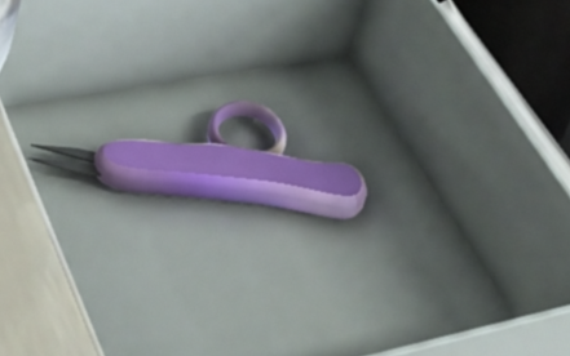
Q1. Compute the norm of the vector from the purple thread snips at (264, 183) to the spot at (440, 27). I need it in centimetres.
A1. 9.2 cm

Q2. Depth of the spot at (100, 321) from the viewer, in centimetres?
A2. 51.8 cm

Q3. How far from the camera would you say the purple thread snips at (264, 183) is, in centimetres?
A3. 56.3 cm

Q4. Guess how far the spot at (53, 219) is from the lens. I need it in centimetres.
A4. 54.7 cm

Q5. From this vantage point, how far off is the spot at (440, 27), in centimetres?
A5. 57.0 cm

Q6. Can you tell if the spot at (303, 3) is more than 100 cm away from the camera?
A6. No

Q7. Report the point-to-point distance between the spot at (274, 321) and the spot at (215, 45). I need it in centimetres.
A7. 13.3 cm

